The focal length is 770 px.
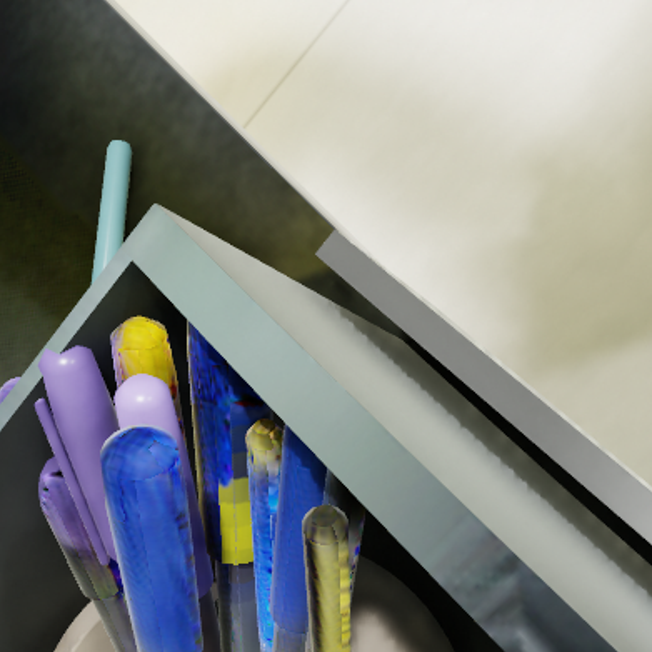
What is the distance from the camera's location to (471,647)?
0.175m

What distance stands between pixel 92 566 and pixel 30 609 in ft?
0.083

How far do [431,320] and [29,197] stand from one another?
0.185 meters

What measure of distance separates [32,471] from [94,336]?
0.092 ft

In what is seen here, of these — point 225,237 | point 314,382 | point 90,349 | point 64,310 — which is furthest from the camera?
point 64,310

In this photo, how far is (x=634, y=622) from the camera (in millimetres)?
91

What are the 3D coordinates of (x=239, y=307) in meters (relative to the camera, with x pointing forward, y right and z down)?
(0.098, -0.011, -0.002)

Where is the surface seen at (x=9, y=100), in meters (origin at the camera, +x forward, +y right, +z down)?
(0.281, -0.112, -0.079)

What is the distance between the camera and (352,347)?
0.409 feet

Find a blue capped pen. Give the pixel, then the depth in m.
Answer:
(155, 559), 0.100 m

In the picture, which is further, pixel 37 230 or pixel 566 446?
pixel 37 230

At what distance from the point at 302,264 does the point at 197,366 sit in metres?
0.111

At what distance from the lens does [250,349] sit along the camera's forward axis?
0.315ft

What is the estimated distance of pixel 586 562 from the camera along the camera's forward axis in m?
0.105

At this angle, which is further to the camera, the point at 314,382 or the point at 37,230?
the point at 37,230

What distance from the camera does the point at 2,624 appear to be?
0.491 feet

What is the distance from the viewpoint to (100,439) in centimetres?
11.8

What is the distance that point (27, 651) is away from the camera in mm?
165
